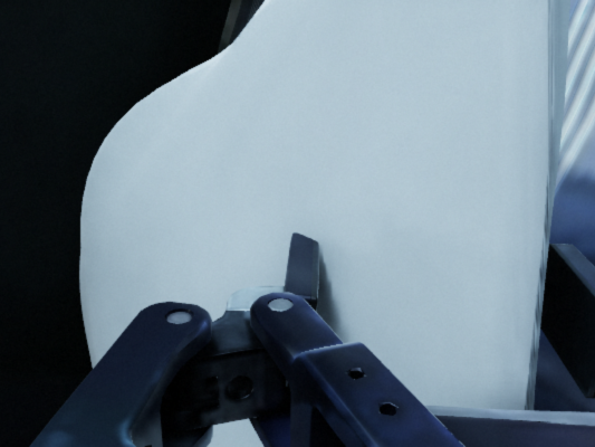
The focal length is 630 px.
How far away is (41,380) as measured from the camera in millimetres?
1473

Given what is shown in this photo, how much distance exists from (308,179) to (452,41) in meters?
0.051

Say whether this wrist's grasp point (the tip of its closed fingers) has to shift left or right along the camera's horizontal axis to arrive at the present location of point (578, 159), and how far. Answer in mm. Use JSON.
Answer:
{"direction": "right", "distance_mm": 79}

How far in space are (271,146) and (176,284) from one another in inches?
2.08

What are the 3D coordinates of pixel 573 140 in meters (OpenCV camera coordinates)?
(0.113, -0.034, 0.259)

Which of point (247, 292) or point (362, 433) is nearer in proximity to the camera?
point (362, 433)

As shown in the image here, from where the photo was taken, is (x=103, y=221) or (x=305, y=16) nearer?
(x=305, y=16)

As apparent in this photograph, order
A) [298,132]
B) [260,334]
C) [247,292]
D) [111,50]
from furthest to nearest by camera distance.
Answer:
[111,50] > [298,132] > [247,292] > [260,334]

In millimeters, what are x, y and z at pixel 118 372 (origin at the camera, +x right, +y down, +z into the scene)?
(-28, 23, 99)

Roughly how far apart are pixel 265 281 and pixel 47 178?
126.8cm

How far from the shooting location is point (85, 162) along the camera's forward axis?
133.0cm

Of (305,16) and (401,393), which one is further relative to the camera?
(305,16)

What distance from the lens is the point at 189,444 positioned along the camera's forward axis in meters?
0.118

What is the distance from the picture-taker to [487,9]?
118 millimetres

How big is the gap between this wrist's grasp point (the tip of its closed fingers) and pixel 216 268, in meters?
0.057

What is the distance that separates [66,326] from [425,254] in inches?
56.86

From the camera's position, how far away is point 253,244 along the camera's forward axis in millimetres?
172

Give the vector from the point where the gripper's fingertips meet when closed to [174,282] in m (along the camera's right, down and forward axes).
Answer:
(-0.071, 0.007, 0.022)

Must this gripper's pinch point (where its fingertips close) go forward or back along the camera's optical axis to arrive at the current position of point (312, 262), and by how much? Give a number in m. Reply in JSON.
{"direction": "back", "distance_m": 0.026}

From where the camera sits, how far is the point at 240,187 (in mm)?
178

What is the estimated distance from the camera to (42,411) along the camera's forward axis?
1.500 metres

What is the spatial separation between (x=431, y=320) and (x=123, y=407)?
0.061 m

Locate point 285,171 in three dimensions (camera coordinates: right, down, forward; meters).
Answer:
(-0.003, -0.014, 0.167)

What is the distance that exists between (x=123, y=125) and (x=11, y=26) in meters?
1.087

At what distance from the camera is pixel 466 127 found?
0.393 feet

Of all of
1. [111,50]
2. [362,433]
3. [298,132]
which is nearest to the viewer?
[362,433]

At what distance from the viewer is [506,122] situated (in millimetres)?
111
